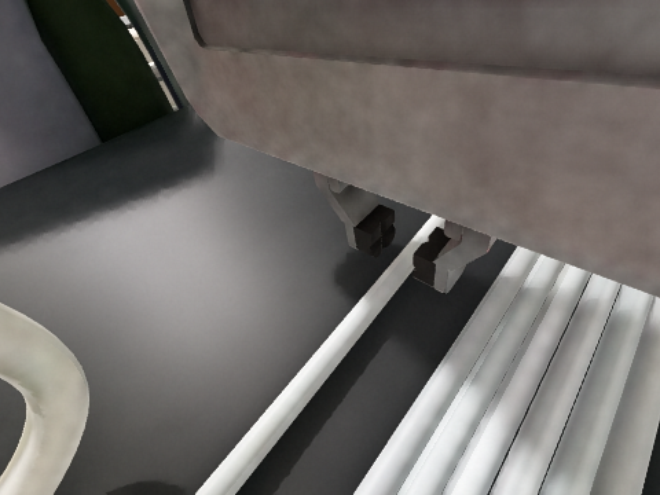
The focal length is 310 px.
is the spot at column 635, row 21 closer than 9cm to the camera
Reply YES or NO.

YES

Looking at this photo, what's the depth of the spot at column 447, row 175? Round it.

about 7cm

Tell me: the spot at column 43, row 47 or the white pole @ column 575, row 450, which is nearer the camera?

the white pole @ column 575, row 450

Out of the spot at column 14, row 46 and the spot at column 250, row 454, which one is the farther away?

the spot at column 14, row 46

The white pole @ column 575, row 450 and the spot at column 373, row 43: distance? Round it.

about 12cm

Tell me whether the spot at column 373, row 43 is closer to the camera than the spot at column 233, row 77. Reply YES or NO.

YES

